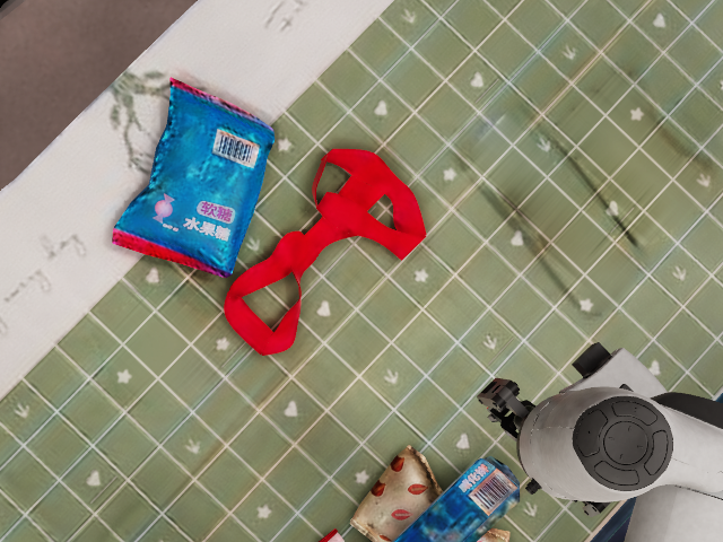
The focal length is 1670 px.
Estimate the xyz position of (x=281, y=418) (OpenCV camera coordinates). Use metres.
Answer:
(-0.083, 0.153, 1.742)

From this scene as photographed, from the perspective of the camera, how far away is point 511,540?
1.750 meters

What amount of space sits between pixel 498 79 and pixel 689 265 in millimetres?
288

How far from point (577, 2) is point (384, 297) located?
390 mm

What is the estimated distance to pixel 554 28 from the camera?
5.981 feet

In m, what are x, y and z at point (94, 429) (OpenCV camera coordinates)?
(-0.275, 0.163, 1.722)

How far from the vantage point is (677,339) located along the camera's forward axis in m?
1.794

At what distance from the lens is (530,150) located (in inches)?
71.01

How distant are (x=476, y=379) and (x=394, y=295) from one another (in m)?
0.124

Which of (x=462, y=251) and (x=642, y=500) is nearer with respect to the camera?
(x=642, y=500)

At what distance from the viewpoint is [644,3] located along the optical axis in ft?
6.026

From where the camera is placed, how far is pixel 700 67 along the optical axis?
1834 millimetres

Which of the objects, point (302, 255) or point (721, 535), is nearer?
point (721, 535)

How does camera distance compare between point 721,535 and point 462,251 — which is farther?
point 462,251

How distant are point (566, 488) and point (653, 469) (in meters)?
0.088

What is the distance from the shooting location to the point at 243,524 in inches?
67.91

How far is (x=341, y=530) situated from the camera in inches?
68.27

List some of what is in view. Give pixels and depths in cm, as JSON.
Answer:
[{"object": "red ribbon bow", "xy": [359, 197], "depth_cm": 176.9}, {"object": "long blue package", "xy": [447, 521], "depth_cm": 168.6}, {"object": "blue snack bag", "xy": [208, 171], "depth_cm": 173.2}]
